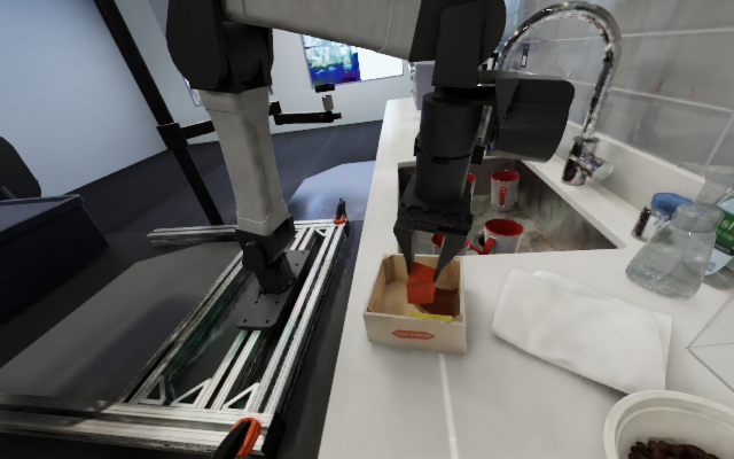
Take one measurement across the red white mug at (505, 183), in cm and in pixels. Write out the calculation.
Actual size ≈ 13.7 cm
Opposite edges: (505, 169), (505, 208)
Size in the image = 208 - 169 = 39 px
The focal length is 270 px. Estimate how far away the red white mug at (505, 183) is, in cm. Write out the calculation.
Distance from the camera = focal length · actual size / size in the image = 270 · 13.7 / 39 = 94.8 cm
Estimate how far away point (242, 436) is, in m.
0.306
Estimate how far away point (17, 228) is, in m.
0.643
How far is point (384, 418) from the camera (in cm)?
31.1
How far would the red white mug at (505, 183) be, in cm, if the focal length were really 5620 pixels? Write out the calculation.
Distance from the camera = focal length · actual size / size in the image = 5620 · 13.7 / 39 = 1974.2 cm
